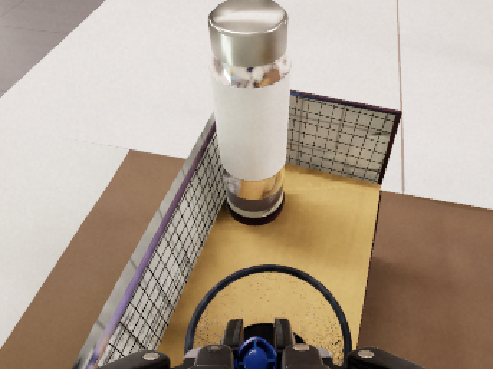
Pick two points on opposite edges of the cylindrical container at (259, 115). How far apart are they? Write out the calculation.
Real size ≈ 5.5 cm
Edges: (214, 111), (288, 111)
Size in pixels = 288 − 214 = 74 px
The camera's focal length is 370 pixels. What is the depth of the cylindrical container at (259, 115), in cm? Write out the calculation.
Depth = focal length × real size ÷ size in pixels = 370 × 5.5 ÷ 74 = 27.5 cm
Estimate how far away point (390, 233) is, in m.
0.535
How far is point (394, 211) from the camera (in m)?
0.560
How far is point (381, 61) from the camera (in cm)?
82.6
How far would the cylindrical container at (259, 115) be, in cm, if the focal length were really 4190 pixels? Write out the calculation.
Depth = focal length × real size ÷ size in pixels = 4190 × 5.5 ÷ 74 = 311.4 cm
